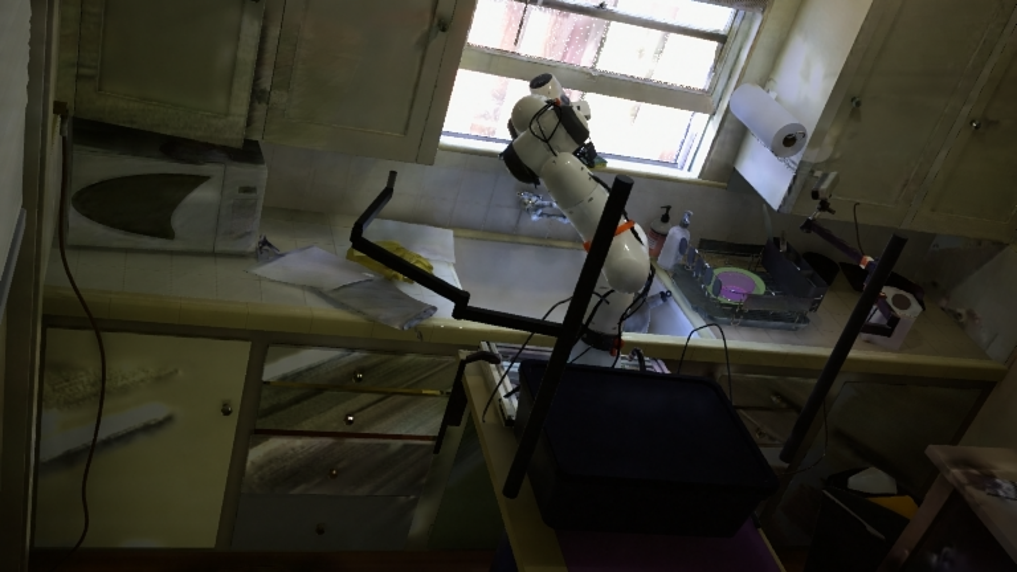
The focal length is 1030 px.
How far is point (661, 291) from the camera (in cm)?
322.6
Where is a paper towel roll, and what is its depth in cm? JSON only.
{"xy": [768, 110], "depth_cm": 295.9}
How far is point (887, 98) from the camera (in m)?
2.979
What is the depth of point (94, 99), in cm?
237.4
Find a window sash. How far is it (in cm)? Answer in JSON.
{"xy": [502, 61], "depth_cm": 300.2}
